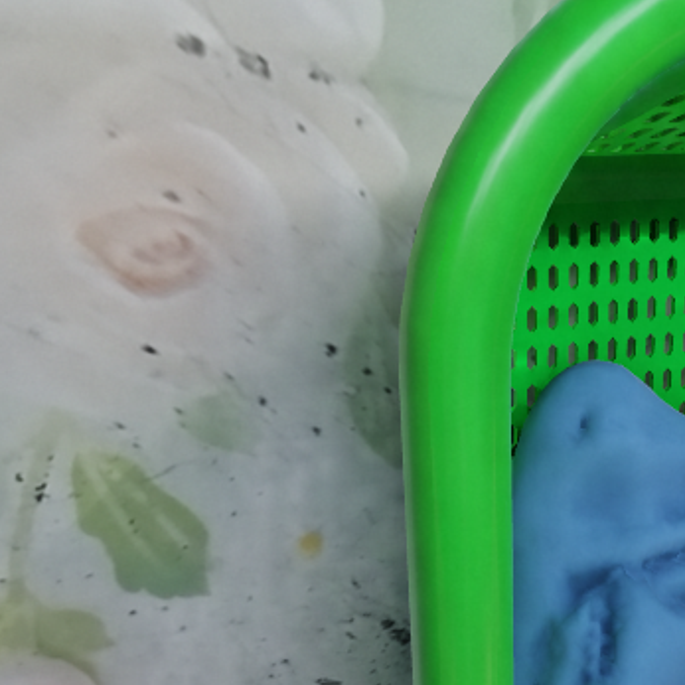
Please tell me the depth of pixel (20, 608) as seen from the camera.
Approximately 203 millimeters.
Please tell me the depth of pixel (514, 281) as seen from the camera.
Approximately 105 millimeters.
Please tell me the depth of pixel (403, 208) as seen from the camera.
Approximately 201 millimeters.
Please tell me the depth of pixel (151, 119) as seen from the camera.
Approximately 185 millimeters.
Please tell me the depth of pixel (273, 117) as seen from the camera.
Approximately 190 millimeters.
